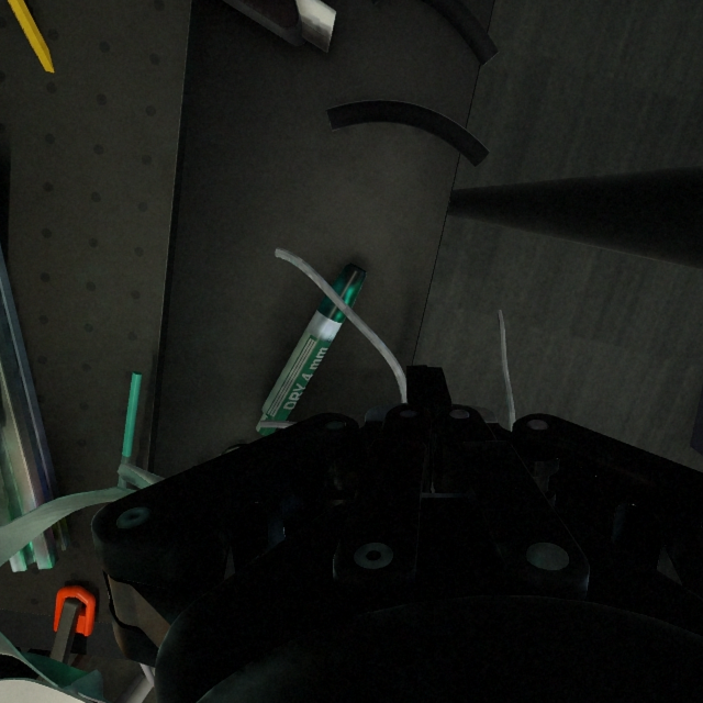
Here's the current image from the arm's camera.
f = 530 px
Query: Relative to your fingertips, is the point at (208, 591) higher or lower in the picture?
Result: In the picture, the point at (208, 591) appears lower than the fingertips.
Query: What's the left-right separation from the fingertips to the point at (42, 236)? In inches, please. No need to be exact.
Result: Taken left-right from the claw, the point at (42, 236) is located 8in left.
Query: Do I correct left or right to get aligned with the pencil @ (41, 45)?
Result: To bring the tool in line with the pencil @ (41, 45), nudge it left.
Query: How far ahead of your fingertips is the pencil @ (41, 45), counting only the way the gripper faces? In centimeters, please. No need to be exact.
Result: The fingertips would draw even with the pencil @ (41, 45) after a forward move of 14cm.
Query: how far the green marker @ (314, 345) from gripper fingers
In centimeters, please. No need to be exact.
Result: The separation between the fingertips and the green marker @ (314, 345) measures 15cm.
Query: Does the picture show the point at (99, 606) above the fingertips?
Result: No.
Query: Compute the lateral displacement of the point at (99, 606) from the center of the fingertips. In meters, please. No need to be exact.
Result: The left/right displacement of the point at (99, 606) relative to the tool tip is 0.22m left.
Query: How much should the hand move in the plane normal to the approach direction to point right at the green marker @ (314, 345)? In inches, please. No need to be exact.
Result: Aligning the claw with the green marker @ (314, 345) in the gripper's own frame takes 2in left and 1in down.
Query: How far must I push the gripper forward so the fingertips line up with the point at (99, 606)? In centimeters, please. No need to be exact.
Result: The forward offset of the point at (99, 606) from the gripper's fingertips along the gripper's pointing direction is 13cm.
